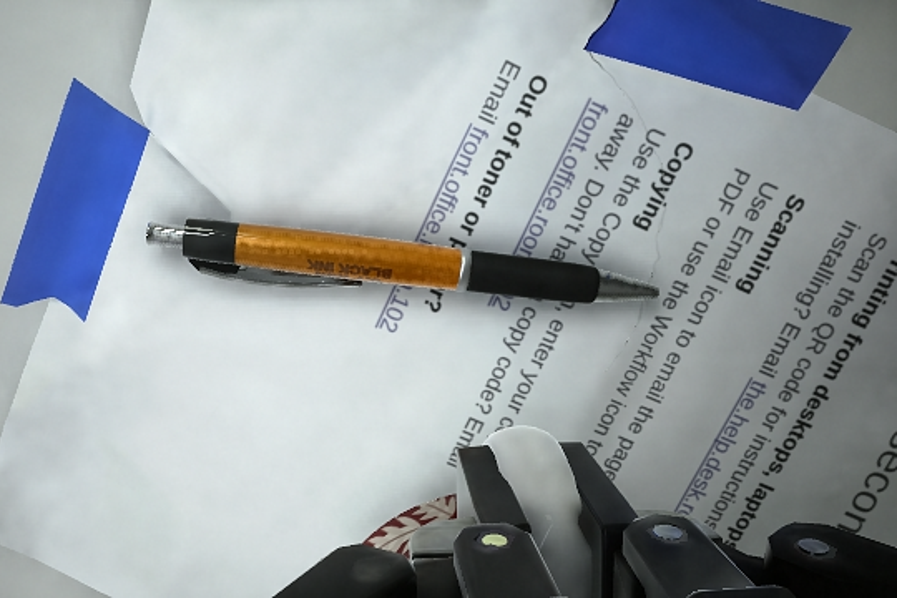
Query: Say how far the tool tip is from the orange pen at pixel (407,254).
Result: Roughly 78 mm
